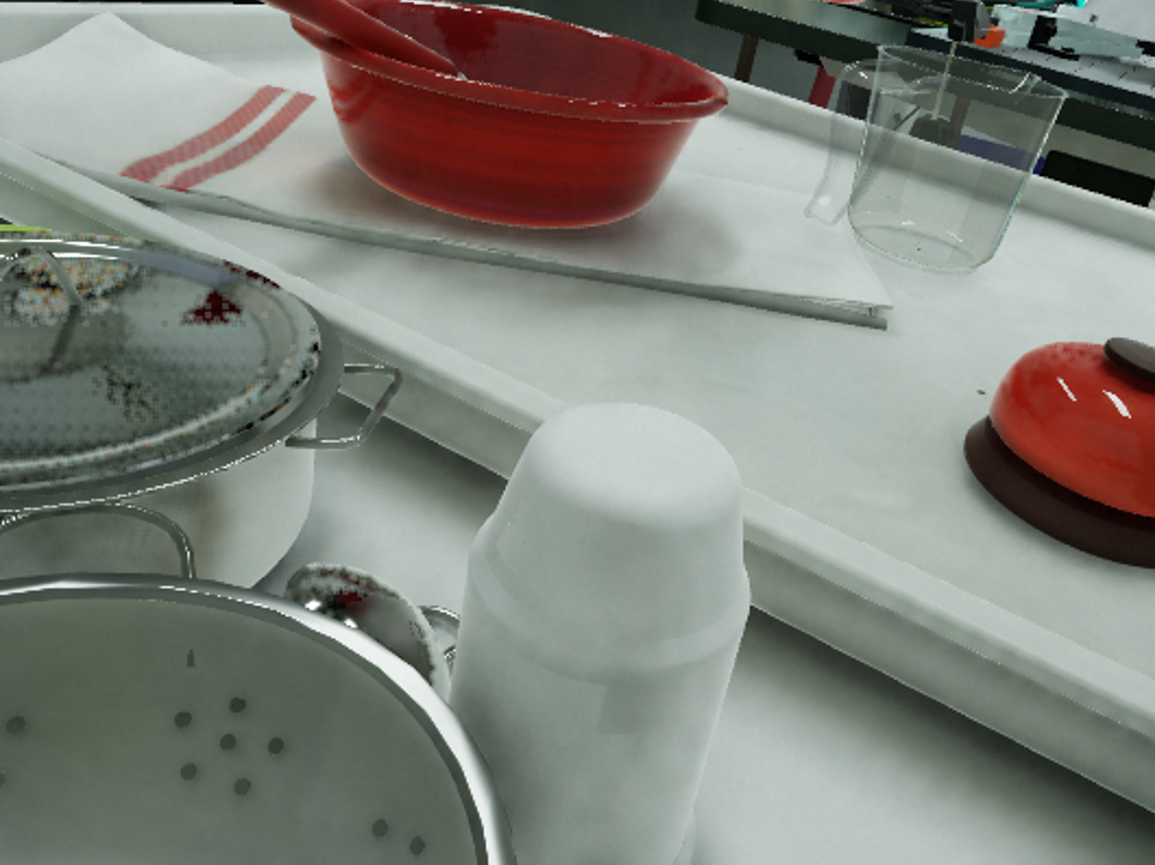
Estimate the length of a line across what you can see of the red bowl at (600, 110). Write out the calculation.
True size ≈ 12.7 cm
Edges: (325, 81), (681, 153)
Size in pixels = √((681 − 325)² + (153 − 81)²) = 363 px
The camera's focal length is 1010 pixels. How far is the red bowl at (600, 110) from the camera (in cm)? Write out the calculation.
Distance from the camera = focal length × true size / size in pixels = 1010 × 12.7 / 363 = 35.3 cm
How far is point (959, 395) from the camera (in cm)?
32.7
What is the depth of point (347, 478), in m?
0.228
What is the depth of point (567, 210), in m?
0.357
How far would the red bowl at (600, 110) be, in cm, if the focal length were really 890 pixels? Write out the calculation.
Distance from the camera = focal length × true size / size in pixels = 890 × 12.7 / 363 = 31.1 cm
